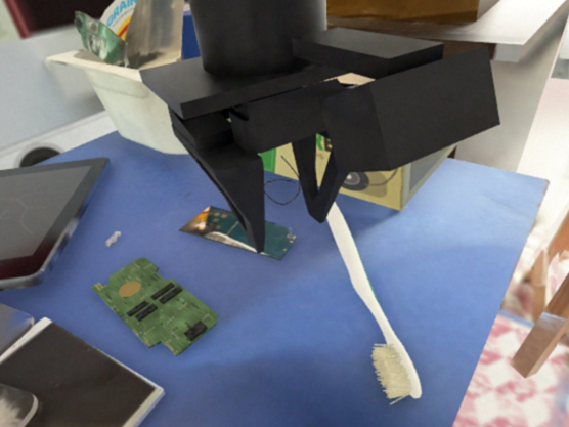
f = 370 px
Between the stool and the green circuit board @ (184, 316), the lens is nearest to the green circuit board.
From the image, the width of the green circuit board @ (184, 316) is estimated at 4.3 centimetres.
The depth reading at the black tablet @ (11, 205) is 34.1 centimetres.
